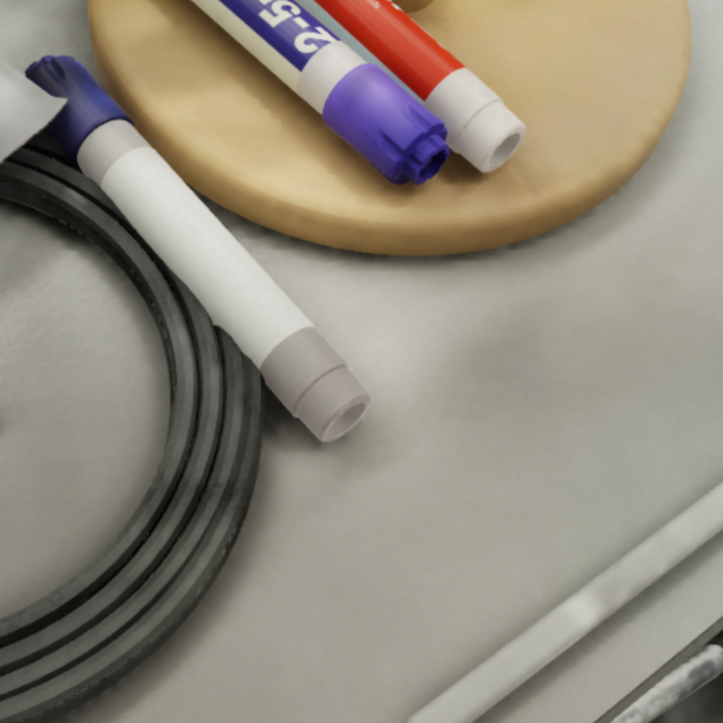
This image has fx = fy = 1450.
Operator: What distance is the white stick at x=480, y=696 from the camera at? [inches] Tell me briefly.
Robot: About 11.8 in.
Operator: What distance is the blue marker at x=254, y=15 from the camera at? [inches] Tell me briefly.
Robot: About 14.0 in.
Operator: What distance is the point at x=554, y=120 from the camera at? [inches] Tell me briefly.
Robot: About 14.6 in.
